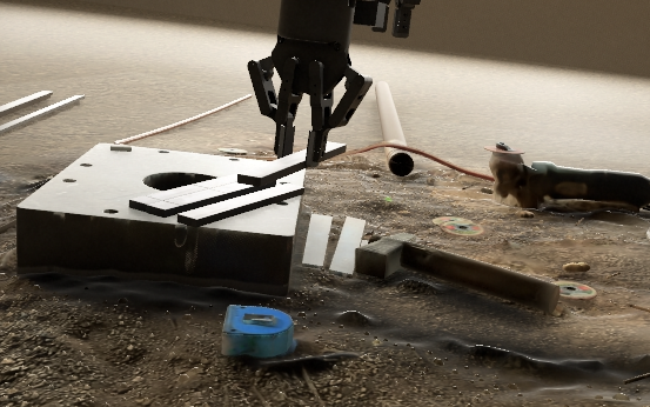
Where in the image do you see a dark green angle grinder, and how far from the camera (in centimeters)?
(554, 192), 136.4 centimeters

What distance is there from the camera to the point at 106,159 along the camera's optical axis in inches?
44.36

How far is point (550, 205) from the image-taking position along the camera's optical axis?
1.373 meters

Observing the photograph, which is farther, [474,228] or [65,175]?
[474,228]

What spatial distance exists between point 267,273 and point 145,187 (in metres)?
0.206

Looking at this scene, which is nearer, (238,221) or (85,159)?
(238,221)

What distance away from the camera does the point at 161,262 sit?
2.940 feet

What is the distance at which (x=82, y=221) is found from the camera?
2.898 ft

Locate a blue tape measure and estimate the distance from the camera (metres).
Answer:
(253, 334), 0.749 metres

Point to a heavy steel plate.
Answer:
[69,234]

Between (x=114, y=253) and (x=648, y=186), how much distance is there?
84.7 cm

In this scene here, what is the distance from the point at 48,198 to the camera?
0.925 metres

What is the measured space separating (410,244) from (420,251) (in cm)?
1.7

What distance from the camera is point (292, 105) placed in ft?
3.007

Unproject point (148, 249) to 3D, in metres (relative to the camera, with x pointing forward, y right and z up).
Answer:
(0.892, -0.179, -0.047)

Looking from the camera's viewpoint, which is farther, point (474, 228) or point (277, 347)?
point (474, 228)

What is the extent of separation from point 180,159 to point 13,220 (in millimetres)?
232

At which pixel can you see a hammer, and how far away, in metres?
(520, 285), 0.939 metres

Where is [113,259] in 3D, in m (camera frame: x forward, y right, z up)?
(0.895, -0.216, -0.057)

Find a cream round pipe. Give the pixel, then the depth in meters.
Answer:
[388,128], 1.871 meters

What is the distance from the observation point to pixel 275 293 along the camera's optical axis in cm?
90.6

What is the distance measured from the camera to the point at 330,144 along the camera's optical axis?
995 millimetres
